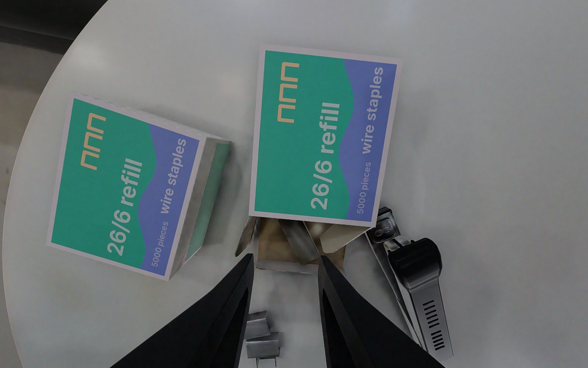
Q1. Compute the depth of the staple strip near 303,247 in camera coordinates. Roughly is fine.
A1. 11 cm

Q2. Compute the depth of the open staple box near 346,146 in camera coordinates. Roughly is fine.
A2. 8 cm

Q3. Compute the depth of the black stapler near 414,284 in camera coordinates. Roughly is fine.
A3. 8 cm

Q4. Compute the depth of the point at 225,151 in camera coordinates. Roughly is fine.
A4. 11 cm

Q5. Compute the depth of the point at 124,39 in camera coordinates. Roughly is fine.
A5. 10 cm

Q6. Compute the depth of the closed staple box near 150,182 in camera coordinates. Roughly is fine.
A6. 8 cm

